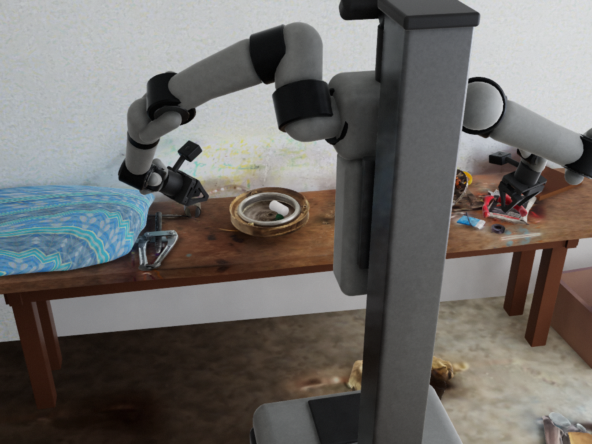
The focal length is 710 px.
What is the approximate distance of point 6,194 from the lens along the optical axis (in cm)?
196.6

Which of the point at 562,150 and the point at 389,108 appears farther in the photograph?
the point at 562,150

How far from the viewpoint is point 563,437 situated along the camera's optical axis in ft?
6.332

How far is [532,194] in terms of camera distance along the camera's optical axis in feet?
5.967

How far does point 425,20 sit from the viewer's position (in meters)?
0.958

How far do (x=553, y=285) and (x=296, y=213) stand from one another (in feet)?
2.774

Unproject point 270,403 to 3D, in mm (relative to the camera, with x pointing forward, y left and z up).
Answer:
(1764, 64, -449)

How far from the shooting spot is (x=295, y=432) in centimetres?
167.9

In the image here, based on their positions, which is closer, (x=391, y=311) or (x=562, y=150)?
(x=391, y=311)

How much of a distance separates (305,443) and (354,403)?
169mm

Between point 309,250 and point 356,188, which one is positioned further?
point 309,250

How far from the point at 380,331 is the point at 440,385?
0.953 m

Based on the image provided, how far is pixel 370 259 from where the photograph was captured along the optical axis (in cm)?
125.3

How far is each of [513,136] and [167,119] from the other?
636 millimetres

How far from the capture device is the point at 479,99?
114.6cm

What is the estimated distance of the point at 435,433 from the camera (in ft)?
5.495

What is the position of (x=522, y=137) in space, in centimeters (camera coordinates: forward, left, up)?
(133.0, -42.1, 15.7)
